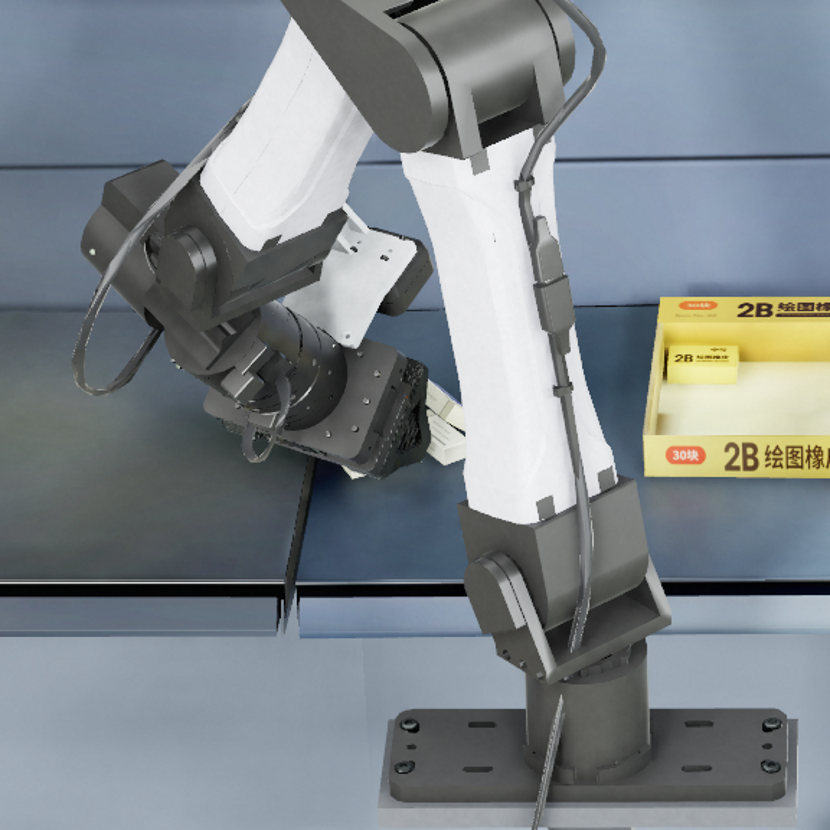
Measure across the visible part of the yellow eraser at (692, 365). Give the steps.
Real span ≈ 3.9 cm
Edge pixels: (667, 365), (737, 365)
Apparent span = 737 - 667 = 70 px
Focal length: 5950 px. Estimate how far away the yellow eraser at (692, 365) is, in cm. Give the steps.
Distance = focal length · real span / apparent span = 5950 · 3.9 / 70 = 331.5 cm
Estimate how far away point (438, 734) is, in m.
3.021
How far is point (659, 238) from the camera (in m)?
3.415
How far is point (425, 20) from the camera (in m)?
2.842
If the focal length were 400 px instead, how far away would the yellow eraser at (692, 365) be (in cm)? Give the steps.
Distance = focal length · real span / apparent span = 400 · 3.9 / 70 = 22.3 cm
